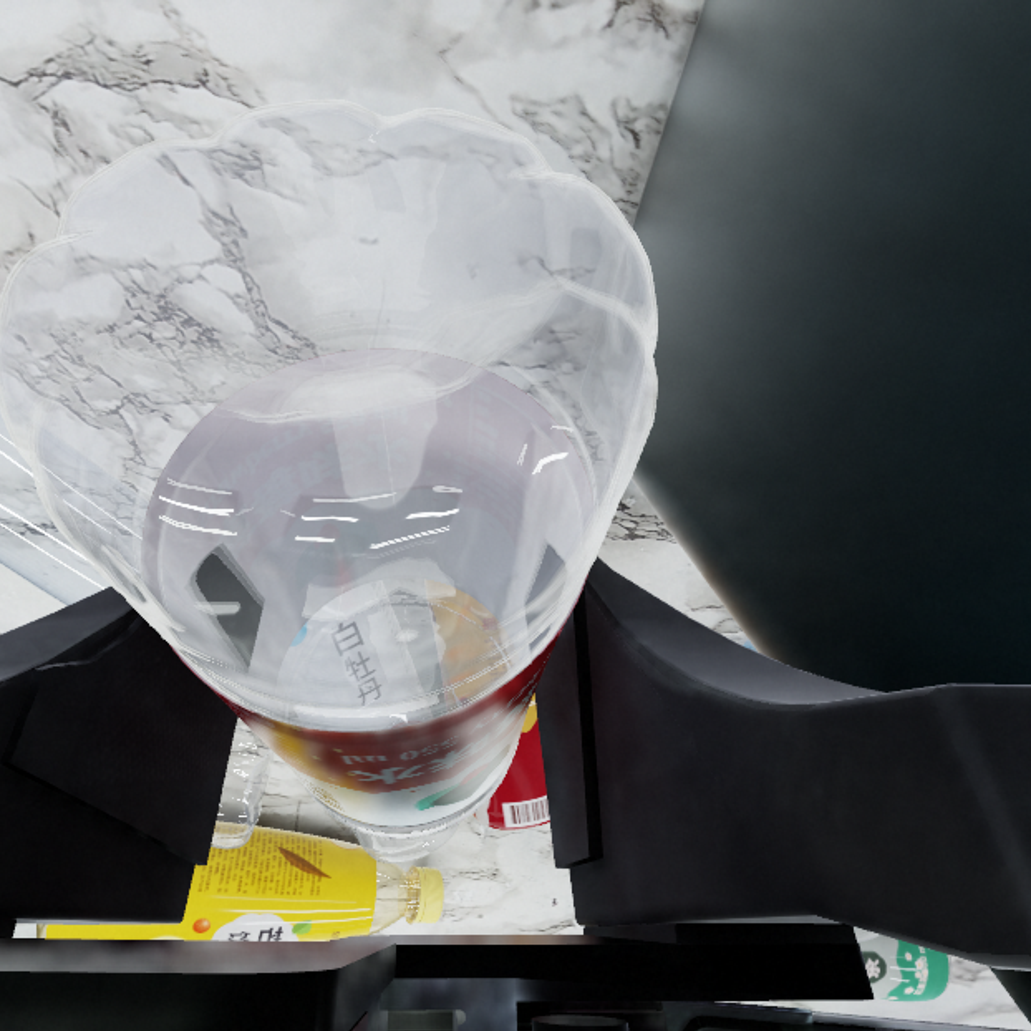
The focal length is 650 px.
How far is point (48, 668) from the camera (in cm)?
7.1
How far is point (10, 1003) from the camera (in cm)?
2.6
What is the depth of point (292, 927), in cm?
36.1
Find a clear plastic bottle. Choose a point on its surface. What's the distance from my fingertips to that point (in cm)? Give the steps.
Where the fingertips would meet: pixel (393, 507), depth ≈ 13.9 cm
Clear plastic bottle: pixel (212, 408), depth ≈ 4.7 cm
Forward = object depth − fingertip depth = 4.7 − 13.9 = -9.2 cm
Right of the fingertips ≈ -0.6 cm
Down from the fingertips ≈ -0.4 cm
Distance = √(forward² + right² + down²) = √((-9.2)² + (-0.6)² + (-0.4)²) = 9.2 cm
